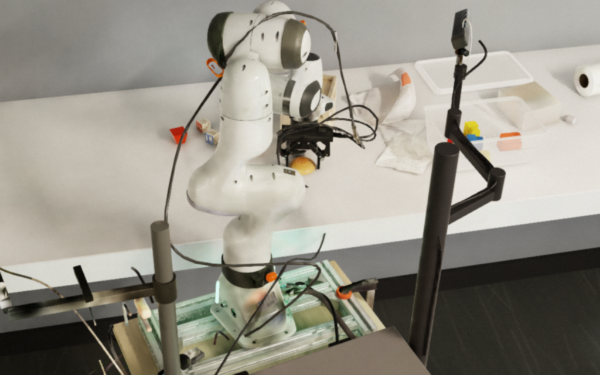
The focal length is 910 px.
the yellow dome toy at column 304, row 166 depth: 2.48 m
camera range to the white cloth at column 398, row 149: 2.58 m
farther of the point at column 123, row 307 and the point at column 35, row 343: the point at column 35, row 343
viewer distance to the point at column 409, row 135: 2.65 m
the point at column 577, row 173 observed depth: 2.52 m
